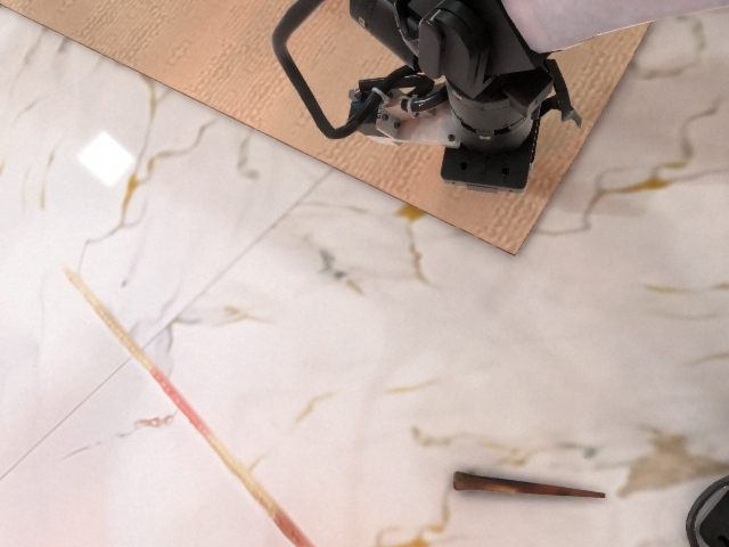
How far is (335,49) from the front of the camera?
65.5cm

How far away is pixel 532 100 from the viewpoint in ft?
1.19

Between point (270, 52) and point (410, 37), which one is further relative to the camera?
point (270, 52)

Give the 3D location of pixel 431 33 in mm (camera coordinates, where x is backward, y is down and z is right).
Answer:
(-314, -118, 33)

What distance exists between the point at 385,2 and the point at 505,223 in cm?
23.2

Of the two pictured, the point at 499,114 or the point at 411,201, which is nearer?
the point at 499,114

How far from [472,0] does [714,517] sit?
37.3cm

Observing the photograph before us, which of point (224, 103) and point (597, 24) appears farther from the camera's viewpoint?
point (224, 103)

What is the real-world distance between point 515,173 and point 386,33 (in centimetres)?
14.0

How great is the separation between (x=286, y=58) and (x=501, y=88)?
137 mm

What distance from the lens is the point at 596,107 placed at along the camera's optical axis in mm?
583

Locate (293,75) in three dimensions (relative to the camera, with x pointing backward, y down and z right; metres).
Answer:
(-0.422, -0.131, -0.047)

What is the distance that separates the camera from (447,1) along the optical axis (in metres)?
0.31

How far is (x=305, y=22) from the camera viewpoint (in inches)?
26.54

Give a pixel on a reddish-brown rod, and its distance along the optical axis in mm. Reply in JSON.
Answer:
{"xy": [498, 483], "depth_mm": 474}

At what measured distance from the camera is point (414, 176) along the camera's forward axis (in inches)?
23.11

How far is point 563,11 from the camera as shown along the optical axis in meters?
0.27

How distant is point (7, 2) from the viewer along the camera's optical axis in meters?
0.76
